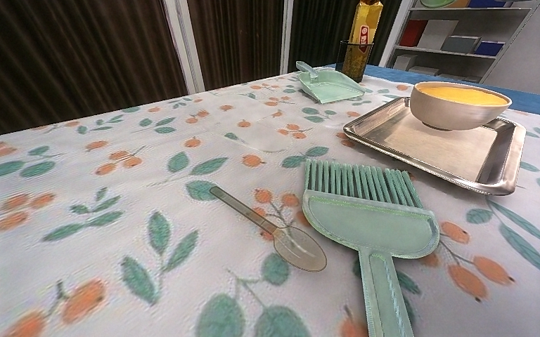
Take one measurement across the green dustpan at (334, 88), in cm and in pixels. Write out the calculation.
Real size ≈ 14.9 cm
Endpoints: (299, 79), (360, 95)
Size in pixels = √((360 − 299)² + (95 − 79)²) = 63 px
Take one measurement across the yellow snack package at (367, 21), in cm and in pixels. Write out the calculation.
Real size ≈ 5.7 cm
Endpoints: (353, 19), (377, 24)
Size in pixels = √((377 − 353)² + (24 − 19)²) = 25 px
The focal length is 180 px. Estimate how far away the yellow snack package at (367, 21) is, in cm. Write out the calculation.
Distance = focal length × real size / size in pixels = 180 × 5.7 / 25 = 41.0 cm
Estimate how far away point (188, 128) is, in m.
0.302
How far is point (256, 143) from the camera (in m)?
0.269
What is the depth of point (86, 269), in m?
0.135
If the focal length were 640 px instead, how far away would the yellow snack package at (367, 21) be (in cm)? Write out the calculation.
Distance = focal length × real size / size in pixels = 640 × 5.7 / 25 = 145.9 cm
